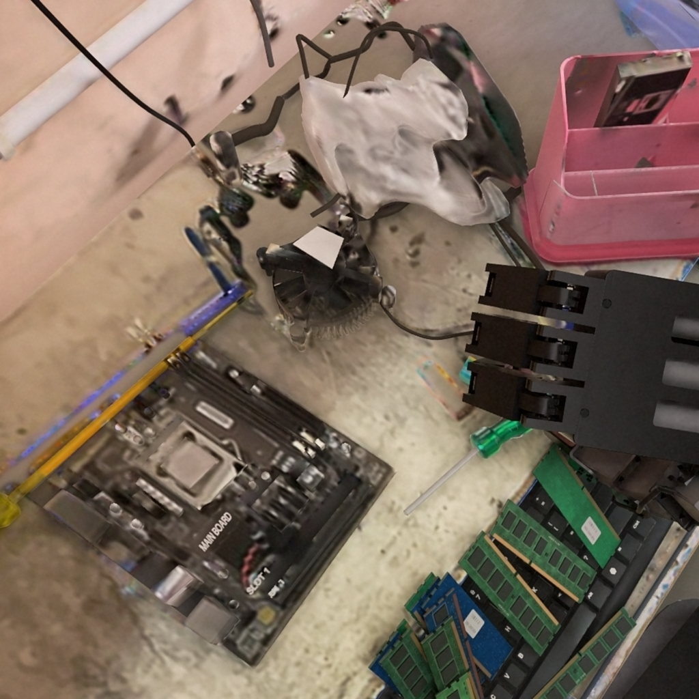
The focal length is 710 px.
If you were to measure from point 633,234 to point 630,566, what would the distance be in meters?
0.28

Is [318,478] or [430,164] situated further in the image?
[430,164]

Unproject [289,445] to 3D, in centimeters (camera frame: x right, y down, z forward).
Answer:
(-4.7, 7.5, 55.9)

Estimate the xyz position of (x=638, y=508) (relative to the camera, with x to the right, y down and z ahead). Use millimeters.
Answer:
(196, 108, 482)

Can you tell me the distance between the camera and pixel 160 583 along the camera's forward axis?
0.50 metres

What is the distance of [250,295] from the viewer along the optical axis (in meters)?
0.61

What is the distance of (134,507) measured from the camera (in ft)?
1.80

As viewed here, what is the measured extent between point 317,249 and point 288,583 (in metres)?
0.26

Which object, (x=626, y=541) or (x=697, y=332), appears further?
(x=626, y=541)

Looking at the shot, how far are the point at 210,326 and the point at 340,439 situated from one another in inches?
5.81

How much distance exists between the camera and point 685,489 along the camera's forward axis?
0.44 m

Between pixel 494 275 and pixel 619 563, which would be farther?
pixel 619 563

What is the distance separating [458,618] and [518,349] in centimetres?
20.8

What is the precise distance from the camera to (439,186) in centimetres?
61.7

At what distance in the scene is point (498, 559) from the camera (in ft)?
1.75

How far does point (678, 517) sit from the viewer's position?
46.6 centimetres

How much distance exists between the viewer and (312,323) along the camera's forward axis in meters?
0.58
